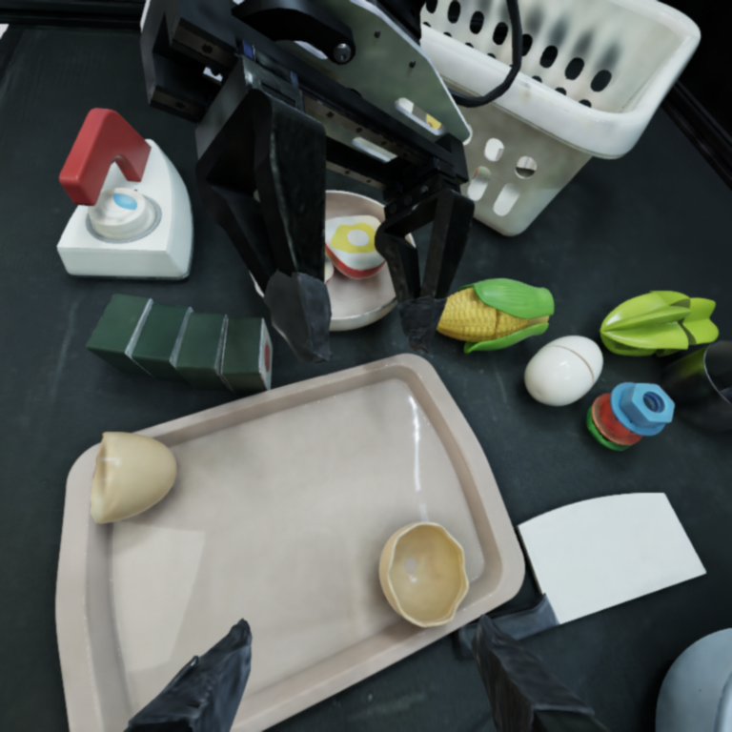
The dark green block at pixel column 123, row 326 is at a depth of 193 mm.
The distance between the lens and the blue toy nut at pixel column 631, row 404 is 203 mm.
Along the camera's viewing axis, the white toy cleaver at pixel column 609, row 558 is 198 mm out.
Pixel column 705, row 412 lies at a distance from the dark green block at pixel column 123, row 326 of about 368 mm.
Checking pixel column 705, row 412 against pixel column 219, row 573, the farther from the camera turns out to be pixel column 705, row 412.
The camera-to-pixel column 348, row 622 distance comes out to 175 mm.
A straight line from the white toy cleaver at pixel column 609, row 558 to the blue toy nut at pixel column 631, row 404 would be 89 mm long.
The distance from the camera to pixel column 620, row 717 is 172 mm.
